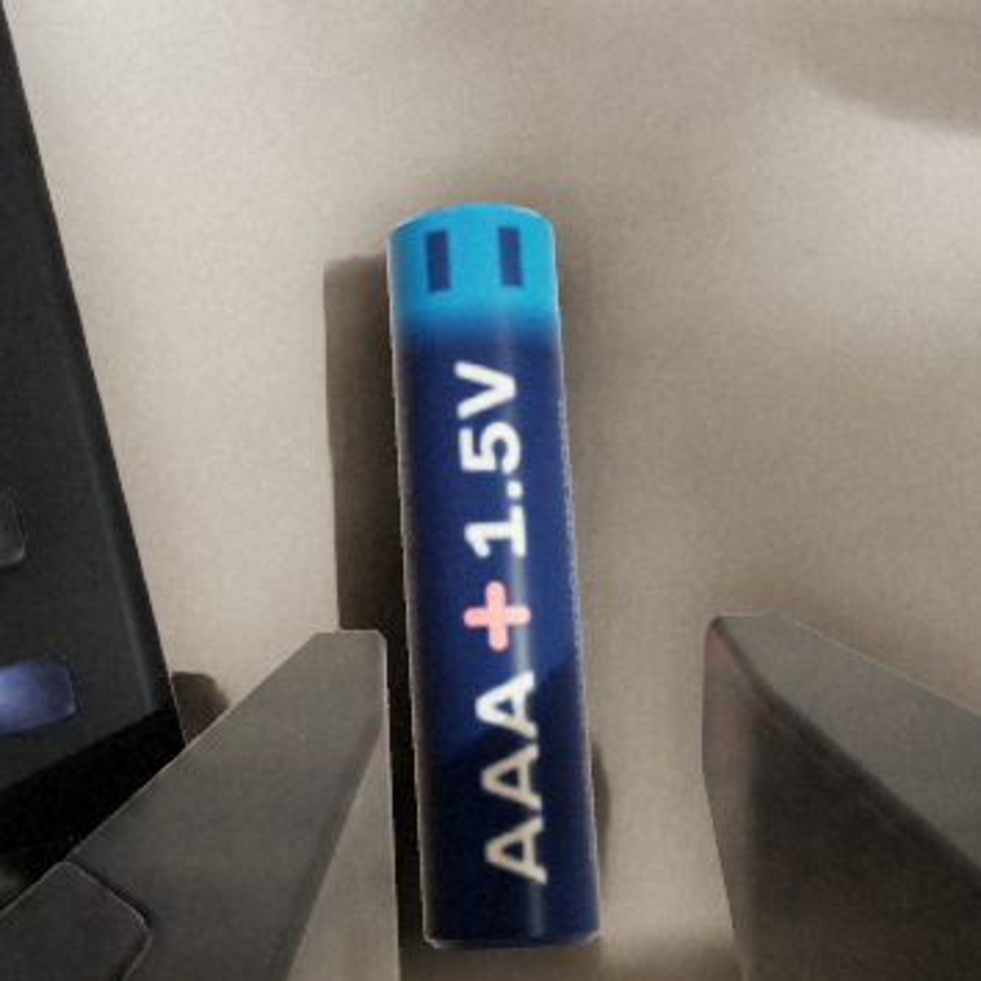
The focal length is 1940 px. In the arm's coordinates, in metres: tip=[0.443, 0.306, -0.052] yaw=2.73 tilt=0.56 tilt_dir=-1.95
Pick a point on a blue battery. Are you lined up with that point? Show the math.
Blue battery: pixel (529, 636)
Where the gripper would land: (541, 715)
Offset right in the image ≈ 0.000 m
Offset up in the image ≈ 0.005 m
Image right, in the arm's axes = (cos(yaw), sin(yaw)) = (cos(2.73), sin(2.73)) = (-0.916, 0.400)
Image up, in the arm's axes = (-sin(yaw), cos(yaw)) = (-0.400, -0.916)
Move = offset right · image right + offset up · image up = 0.000 · (-0.916, 0.400) + 0.005 · (-0.400, -0.916) = (-0.002, -0.005) m
New position = tip + move = (0.443, 0.306) + (-0.002, -0.005) = (0.441, 0.301) m
Distance to move = √((-0.002)² + (-0.005)²) = 0.005 m
Lined up (within 0.02 m)? 0.005 < 0.02, so yes
